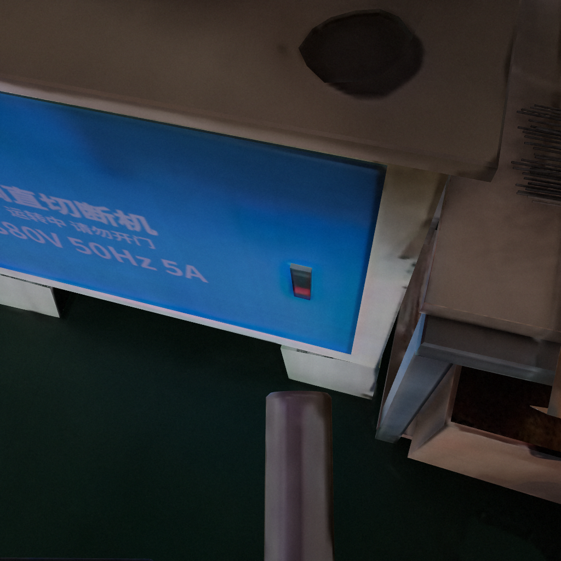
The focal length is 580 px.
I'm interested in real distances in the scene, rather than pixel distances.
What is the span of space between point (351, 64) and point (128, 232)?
0.337 m

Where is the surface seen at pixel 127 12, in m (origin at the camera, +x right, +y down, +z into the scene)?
(-0.106, -0.186, 0.402)

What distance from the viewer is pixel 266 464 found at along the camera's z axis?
0.450ft

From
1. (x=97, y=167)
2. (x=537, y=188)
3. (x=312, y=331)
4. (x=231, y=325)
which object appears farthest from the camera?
(x=231, y=325)

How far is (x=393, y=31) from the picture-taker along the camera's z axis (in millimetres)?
389

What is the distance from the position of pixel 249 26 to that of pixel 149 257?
351mm

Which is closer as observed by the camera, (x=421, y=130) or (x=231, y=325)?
(x=421, y=130)

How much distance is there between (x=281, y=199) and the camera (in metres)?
0.472

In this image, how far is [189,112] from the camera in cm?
36.7

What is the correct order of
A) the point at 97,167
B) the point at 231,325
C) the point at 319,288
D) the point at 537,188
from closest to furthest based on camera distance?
1. the point at 537,188
2. the point at 97,167
3. the point at 319,288
4. the point at 231,325

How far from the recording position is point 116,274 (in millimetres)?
775

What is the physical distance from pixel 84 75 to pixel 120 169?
0.126 m

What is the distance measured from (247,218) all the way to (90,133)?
148 millimetres

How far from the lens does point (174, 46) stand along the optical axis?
0.387m

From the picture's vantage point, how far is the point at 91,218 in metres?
0.622

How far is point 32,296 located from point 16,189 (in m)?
0.413

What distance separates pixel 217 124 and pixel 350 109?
0.280 feet

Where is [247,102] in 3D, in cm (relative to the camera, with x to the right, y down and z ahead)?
(-2.1, -11.2, 36.5)

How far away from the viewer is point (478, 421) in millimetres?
811

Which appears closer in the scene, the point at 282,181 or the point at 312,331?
the point at 282,181

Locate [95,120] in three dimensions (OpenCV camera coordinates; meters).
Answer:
(-0.141, -0.121, 0.440)

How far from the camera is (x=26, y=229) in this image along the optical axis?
71.2 cm

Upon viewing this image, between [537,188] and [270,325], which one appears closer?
[537,188]
